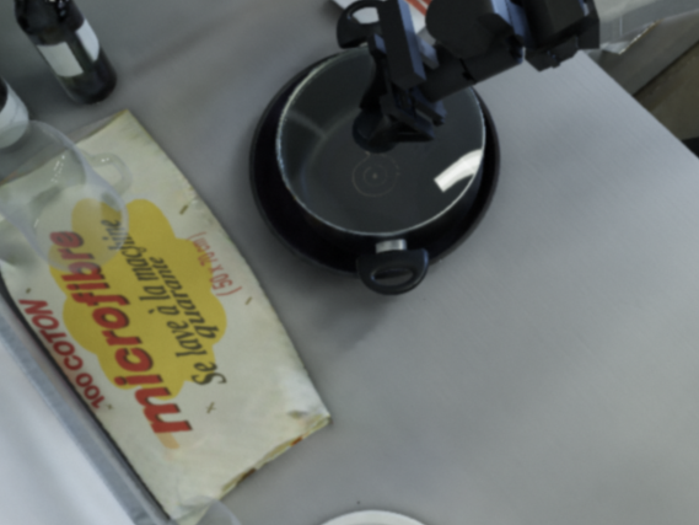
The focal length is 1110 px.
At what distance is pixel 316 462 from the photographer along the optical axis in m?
1.316

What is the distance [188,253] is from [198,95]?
0.229 metres

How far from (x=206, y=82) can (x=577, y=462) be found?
0.692m

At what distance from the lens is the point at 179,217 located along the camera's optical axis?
143.2 centimetres

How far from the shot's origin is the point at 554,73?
4.767 ft

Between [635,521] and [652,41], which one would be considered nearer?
[635,521]

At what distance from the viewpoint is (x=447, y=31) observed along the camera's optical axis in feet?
3.550

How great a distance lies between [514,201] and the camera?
1400mm

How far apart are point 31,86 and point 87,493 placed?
65.6 cm

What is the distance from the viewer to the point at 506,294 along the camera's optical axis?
136.2 cm

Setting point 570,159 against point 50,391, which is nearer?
point 50,391

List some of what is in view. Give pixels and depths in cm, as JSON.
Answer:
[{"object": "yellow printed towel", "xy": [154, 369], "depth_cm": 136.8}]

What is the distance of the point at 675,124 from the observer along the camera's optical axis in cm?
240.9

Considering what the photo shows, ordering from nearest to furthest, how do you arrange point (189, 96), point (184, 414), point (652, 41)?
point (184, 414) → point (189, 96) → point (652, 41)

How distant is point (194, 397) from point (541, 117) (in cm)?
56.6

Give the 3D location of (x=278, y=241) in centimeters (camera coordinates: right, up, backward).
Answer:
(-9.1, 2.7, -141.4)

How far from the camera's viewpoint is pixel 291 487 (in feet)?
4.296

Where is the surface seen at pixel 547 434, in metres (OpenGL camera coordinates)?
(0.231, -0.201, -1.301)
